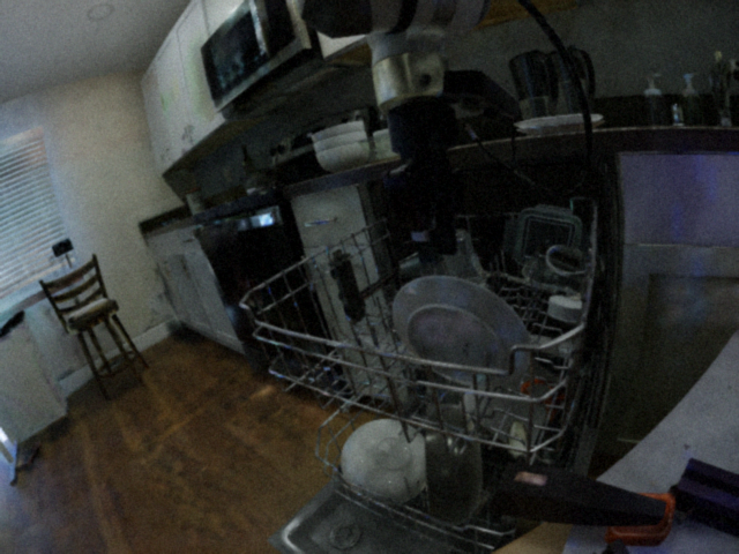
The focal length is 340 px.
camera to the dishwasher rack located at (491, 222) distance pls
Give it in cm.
74.5 centimeters

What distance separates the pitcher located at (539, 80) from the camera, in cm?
79.2 centimeters

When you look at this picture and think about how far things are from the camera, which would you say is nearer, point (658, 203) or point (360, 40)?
Point (658, 203)

